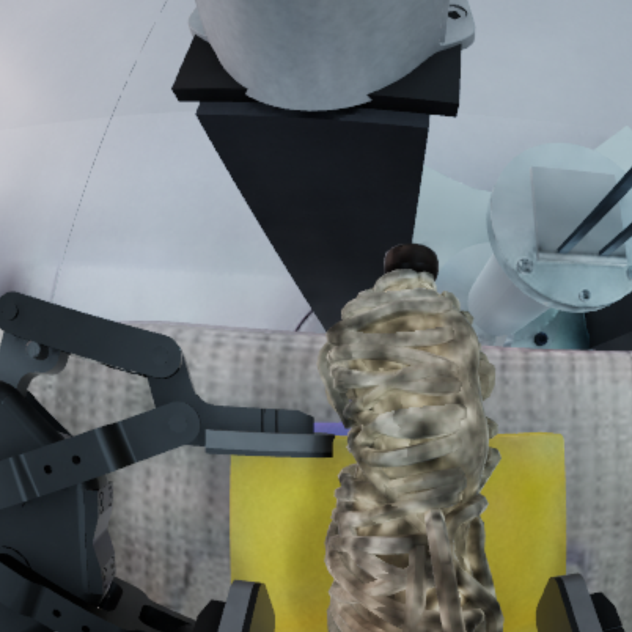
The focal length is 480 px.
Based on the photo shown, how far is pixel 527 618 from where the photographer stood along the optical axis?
11.5cm

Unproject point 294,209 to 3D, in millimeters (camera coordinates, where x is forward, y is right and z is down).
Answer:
(389, -18, -87)

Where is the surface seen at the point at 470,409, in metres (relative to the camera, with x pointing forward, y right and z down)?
(0.097, 0.032, 0.020)

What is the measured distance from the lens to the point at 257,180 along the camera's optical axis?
0.345 meters

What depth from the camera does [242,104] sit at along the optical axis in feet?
0.871

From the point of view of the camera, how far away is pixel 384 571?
0.274ft

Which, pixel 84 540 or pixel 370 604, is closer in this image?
pixel 370 604

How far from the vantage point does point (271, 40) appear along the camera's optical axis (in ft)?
0.691

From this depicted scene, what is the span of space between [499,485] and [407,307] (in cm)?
6.4

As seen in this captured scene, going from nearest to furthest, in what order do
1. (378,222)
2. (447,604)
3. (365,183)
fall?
(447,604) < (365,183) < (378,222)

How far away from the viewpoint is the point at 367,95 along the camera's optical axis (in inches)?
9.50

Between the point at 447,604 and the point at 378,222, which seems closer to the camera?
the point at 447,604

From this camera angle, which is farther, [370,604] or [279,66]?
[279,66]

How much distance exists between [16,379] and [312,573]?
0.337 ft

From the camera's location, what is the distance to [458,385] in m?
0.095

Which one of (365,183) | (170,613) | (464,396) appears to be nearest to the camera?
(464,396)

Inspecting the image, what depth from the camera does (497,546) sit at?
122mm

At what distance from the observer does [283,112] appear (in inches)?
10.24

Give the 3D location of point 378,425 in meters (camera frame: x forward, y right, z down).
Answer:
(0.097, 0.012, 0.023)

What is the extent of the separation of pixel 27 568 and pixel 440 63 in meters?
0.294

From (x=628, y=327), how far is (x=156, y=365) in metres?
0.726

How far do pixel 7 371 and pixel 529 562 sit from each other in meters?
0.163

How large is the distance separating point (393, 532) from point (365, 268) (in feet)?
1.421
